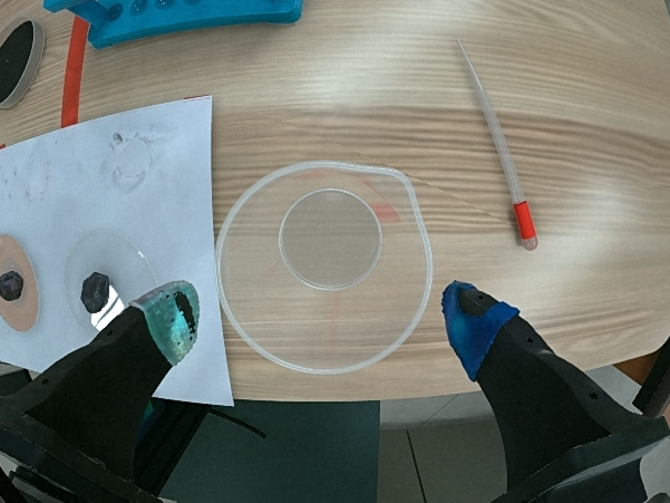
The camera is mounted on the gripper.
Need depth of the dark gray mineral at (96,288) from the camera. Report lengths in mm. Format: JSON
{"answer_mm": 196}
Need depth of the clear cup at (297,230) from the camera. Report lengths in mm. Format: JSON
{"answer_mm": 202}
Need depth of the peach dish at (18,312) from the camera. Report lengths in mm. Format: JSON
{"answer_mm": 224}
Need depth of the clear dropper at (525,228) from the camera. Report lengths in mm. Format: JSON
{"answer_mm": 197}
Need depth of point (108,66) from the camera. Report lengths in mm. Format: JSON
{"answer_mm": 192}
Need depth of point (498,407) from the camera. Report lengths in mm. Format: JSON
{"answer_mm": 93}
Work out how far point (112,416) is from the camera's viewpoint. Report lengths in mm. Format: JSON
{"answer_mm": 80}
